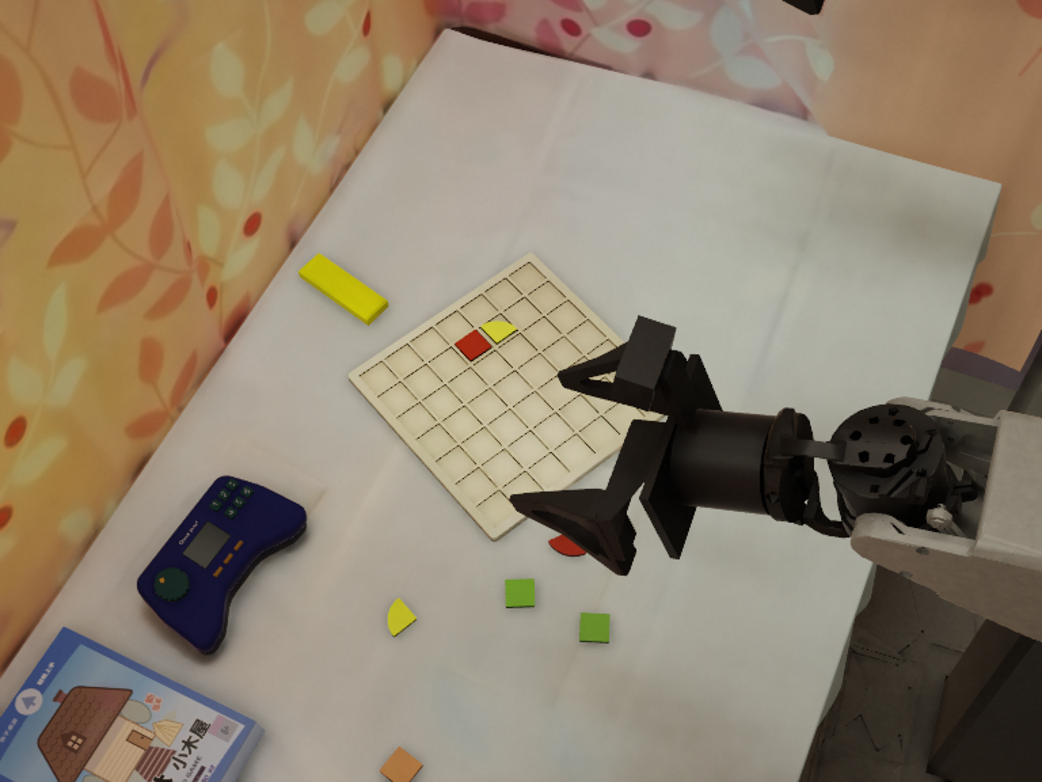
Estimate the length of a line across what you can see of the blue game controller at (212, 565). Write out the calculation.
True size ≈ 14.3 cm
Edges: (168, 626), (269, 489)
Apparent size = sqrt((269 - 168)^2 + (626 - 489)^2) = 170 px
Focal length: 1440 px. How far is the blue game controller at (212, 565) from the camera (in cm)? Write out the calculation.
Distance = focal length * true size / apparent size = 1440 * 14.3 / 170 = 121.1 cm
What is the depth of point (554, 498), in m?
0.836
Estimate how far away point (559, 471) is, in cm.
128.3
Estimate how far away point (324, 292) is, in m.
1.388
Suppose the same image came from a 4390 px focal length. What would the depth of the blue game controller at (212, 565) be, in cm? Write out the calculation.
Distance = focal length * true size / apparent size = 4390 * 14.3 / 170 = 369.3 cm
